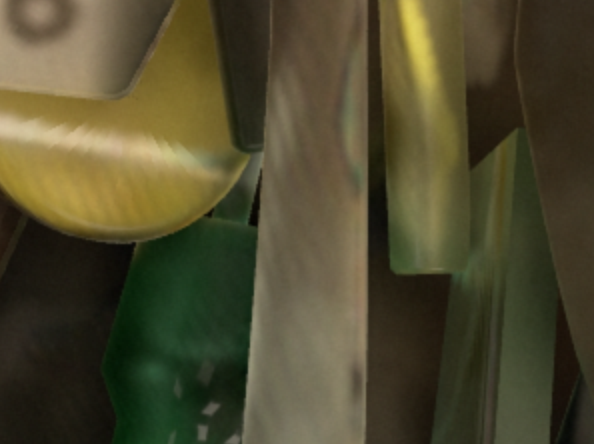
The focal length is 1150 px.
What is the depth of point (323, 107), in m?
0.104
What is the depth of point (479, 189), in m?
0.148
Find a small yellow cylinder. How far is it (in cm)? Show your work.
Location: (423, 71)
Edges: (384, 118), (465, 114)
Span in pixels = √((465 - 384)² + (118 - 114)²) = 81 px
Physical span ≈ 1.1 cm
Distance from the camera = focal length · physical span / span in pixels = 1150 · 1.1 / 81 = 15.6 cm
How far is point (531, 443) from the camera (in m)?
0.125
